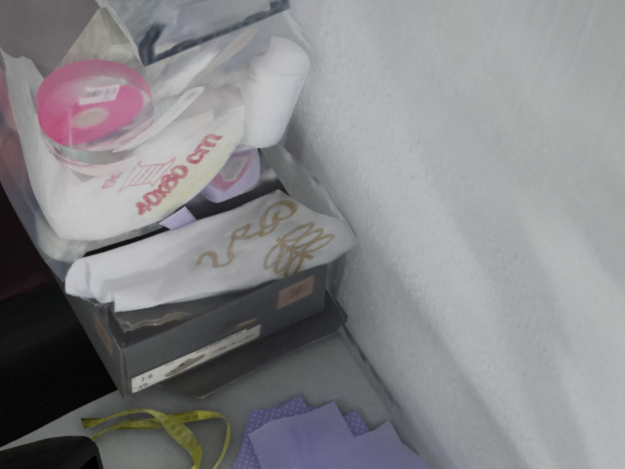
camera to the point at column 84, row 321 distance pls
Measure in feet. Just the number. 5
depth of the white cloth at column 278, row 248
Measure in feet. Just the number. 5
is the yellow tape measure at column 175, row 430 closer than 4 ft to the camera no
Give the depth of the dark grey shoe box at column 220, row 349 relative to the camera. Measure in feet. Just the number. 5
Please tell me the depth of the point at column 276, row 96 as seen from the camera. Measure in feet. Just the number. 4
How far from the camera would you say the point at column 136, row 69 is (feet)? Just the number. 4
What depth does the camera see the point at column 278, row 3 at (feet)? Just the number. 4
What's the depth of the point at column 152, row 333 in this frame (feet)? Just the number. 5
